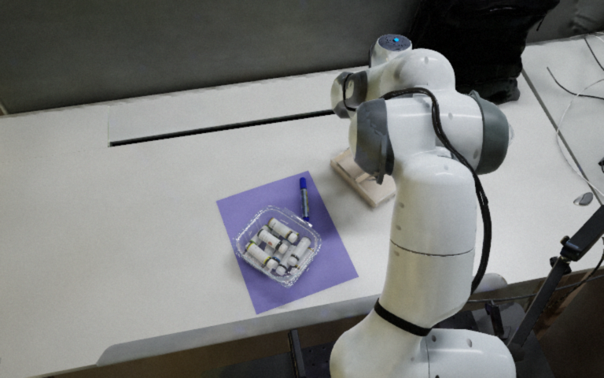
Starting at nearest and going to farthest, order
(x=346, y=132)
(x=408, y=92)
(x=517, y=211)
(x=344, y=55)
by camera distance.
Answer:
1. (x=408, y=92)
2. (x=517, y=211)
3. (x=346, y=132)
4. (x=344, y=55)

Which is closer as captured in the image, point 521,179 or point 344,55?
point 521,179

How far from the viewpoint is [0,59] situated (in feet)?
4.395

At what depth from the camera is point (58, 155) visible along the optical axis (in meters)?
1.419

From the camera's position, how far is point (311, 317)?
118.7 cm

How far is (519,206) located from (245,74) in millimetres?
862

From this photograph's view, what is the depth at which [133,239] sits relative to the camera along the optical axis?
1.281 metres

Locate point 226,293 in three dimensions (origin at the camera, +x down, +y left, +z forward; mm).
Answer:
(245, 176, 1207)

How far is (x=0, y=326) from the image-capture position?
3.805 ft

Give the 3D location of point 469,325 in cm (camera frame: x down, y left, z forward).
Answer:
(29.9, -36.8, 112.6)

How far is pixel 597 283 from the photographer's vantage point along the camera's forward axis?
6.552 ft

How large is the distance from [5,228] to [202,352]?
83.0 cm

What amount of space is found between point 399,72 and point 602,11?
125.9 centimetres

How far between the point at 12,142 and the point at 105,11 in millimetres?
475

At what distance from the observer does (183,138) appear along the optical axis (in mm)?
1456

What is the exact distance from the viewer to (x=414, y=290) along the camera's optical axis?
0.647 m

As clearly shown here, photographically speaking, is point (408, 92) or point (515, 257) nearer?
point (408, 92)
